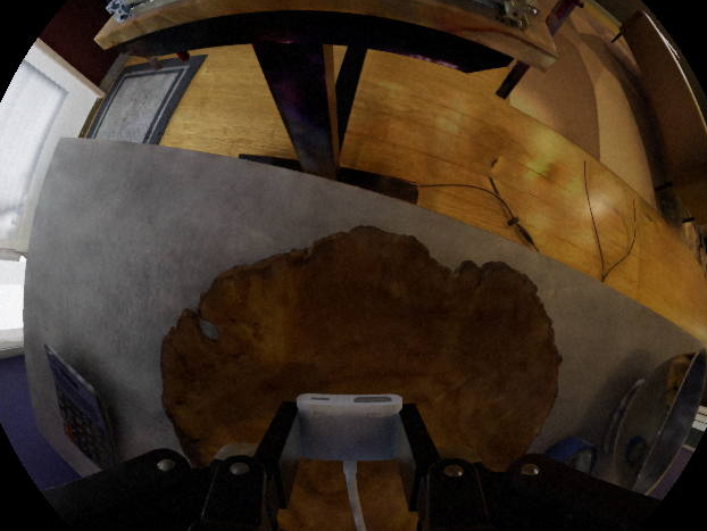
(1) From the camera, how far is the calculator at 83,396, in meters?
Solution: Roughly 0.132 meters from the viewpoint.
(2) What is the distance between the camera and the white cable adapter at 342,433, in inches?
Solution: Close to 3.2 inches.
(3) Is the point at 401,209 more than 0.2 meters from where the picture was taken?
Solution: No.
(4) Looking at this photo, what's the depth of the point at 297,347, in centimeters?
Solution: Approximately 13.4 centimeters.
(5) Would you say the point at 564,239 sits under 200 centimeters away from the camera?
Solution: Yes.
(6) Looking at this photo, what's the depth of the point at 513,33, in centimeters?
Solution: 15.6 centimeters from the camera.
